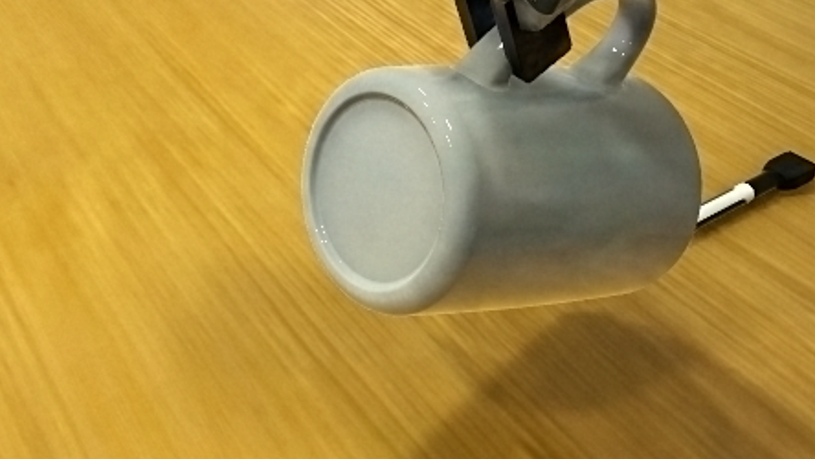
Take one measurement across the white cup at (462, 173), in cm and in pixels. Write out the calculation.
Real span ≈ 14.2 cm
Opposite edges: (304, 217), (680, 114)
Apparent span = √((680 - 304)² + (217 - 114)²) = 390 px
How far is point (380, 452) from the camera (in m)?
0.387
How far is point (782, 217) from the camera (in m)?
0.513
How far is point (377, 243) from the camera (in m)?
0.335
